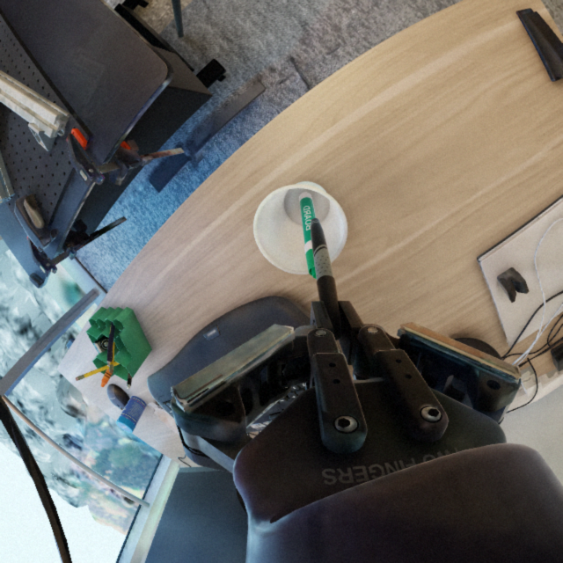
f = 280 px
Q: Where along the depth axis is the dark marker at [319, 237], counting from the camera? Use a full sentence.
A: The distance from the camera to the dark marker at [319, 237] is 21 centimeters.
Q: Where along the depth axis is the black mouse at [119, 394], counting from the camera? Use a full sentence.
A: The distance from the camera to the black mouse at [119, 394] is 66 centimeters.
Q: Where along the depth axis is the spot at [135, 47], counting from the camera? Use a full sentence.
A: The distance from the camera to the spot at [135, 47] is 26 centimeters.
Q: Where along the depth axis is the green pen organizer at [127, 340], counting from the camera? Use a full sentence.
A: The distance from the camera to the green pen organizer at [127, 340] is 48 centimeters.
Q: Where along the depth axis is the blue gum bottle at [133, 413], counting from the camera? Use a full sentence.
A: The distance from the camera to the blue gum bottle at [133, 413] is 63 centimeters.
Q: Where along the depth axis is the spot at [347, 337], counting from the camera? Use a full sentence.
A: The distance from the camera to the spot at [347, 337] is 14 centimeters.
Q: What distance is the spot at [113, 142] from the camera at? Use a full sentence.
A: As far as I can tell, the spot at [113, 142] is 33 centimeters from the camera.
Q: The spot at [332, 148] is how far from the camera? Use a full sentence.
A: The z-distance from the camera to the spot at [332, 148] is 31 centimeters.
